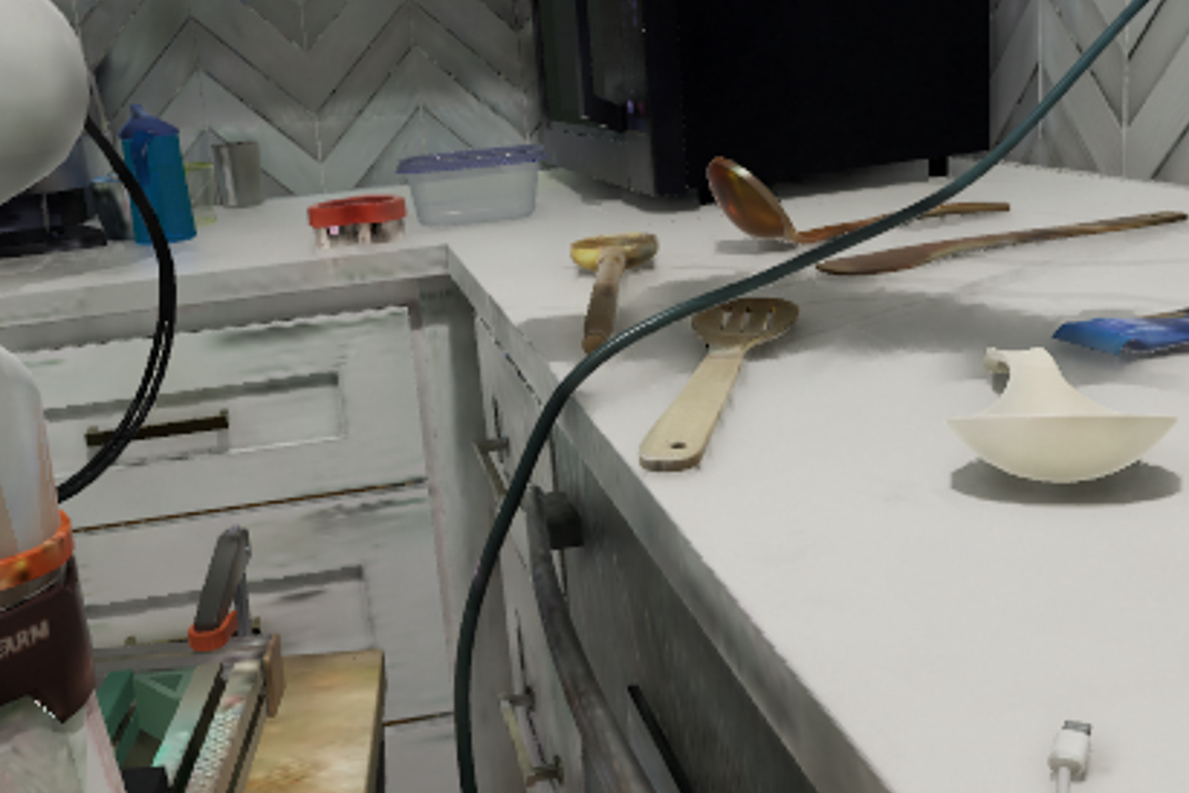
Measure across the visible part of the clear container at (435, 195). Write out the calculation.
Actual size ≈ 12.8 cm
Edges: (414, 201), (535, 189)
Size in pixels = √((535 - 414)² + (201 - 189)²) = 122 px
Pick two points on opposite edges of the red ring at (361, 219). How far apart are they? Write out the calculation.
Actual size ≈ 9.7 cm
Edges: (310, 225), (407, 215)
Size in pixels = √((407 - 310)² + (225 - 215)²) = 98 px
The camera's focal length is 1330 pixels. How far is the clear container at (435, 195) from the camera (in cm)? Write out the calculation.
Depth = focal length × actual size / size in pixels = 1330 × 12.8 / 122 = 139.5 cm
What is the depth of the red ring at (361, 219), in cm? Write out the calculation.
Depth = focal length × actual size / size in pixels = 1330 × 9.7 / 98 = 131.6 cm
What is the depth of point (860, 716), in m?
0.348
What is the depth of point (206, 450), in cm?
132.5
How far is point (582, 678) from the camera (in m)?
0.584
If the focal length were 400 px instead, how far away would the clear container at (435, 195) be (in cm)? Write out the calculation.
Depth = focal length × actual size / size in pixels = 400 × 12.8 / 122 = 42.0 cm
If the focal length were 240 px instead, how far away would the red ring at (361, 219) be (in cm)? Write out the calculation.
Depth = focal length × actual size / size in pixels = 240 × 9.7 / 98 = 23.8 cm
